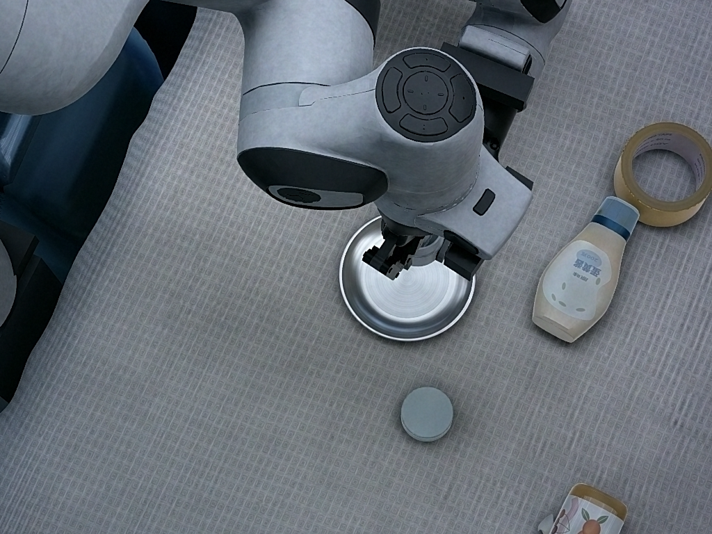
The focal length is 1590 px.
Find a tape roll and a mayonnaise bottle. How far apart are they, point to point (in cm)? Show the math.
Tape roll: at (694, 151), depth: about 162.5 cm
Mayonnaise bottle: at (568, 295), depth: about 157.7 cm
Offset in the image plane: about 19.9 cm
Depth offset = 162.5 - 157.7 = 4.8 cm
Total distance = sqrt(offset in the image plane^2 + depth offset^2) = sqrt(19.9^2 + 4.8^2) = 20.5 cm
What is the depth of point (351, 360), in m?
1.610
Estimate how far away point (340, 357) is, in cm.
161.1
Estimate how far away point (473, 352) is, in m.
1.610
